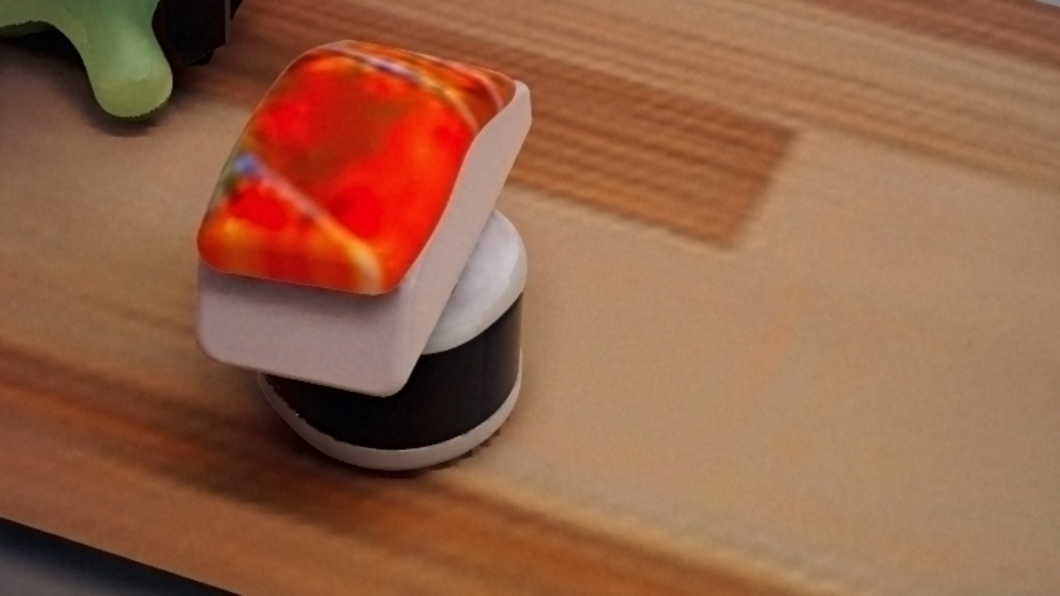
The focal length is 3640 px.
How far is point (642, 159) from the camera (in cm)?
55.8
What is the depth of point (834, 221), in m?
0.548
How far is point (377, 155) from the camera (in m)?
0.478
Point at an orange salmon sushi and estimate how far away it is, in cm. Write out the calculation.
Pixel: (369, 246)
Edges: (270, 373), (420, 53)
Size in the image = √((420 - 270)² + (373 - 53)²) = 353 px
Physical size ≈ 5.0 cm
Distance = focal length · physical size / size in the image = 3640 · 5.0 / 353 = 51.6 cm
